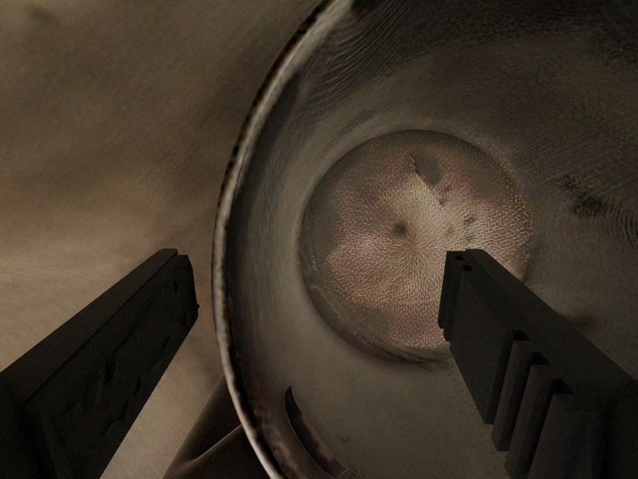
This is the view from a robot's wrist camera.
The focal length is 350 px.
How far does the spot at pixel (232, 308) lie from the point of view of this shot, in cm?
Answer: 6.6 centimeters
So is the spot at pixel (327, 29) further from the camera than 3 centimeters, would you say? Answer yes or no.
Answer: Yes
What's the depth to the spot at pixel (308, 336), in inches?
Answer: 5.5 inches
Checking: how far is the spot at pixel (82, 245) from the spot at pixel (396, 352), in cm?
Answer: 16.1 centimeters
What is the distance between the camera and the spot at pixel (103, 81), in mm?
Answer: 105 millimeters
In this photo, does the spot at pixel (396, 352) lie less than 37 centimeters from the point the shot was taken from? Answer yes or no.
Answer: Yes
